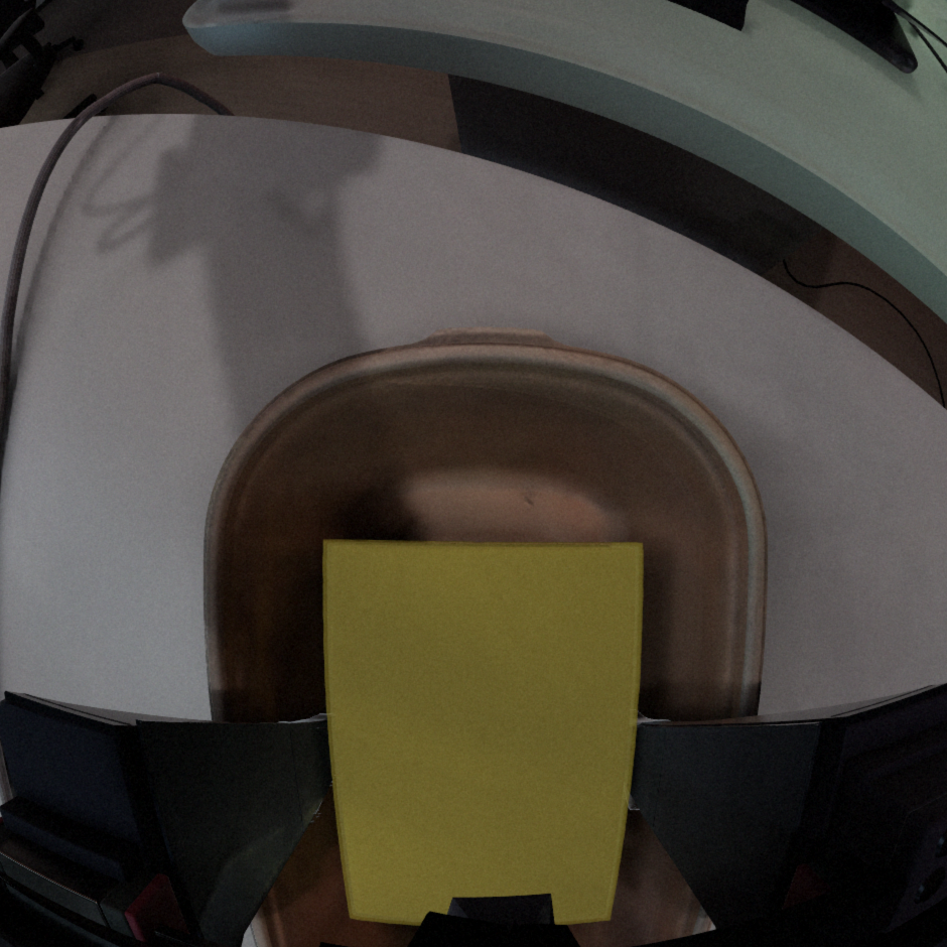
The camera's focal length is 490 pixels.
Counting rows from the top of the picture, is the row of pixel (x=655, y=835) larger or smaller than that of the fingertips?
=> Larger
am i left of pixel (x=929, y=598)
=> Yes
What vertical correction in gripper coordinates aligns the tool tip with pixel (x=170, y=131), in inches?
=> 9.5 inches up
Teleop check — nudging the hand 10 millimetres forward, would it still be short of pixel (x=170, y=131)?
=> Yes
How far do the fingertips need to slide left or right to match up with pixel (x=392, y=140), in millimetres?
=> 33 millimetres left
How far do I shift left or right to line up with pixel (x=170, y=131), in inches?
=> 5.9 inches left
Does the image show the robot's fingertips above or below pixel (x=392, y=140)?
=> Below
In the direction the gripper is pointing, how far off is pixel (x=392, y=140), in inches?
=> 1.0 inches
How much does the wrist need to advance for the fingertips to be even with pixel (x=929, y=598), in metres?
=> 0.015 metres
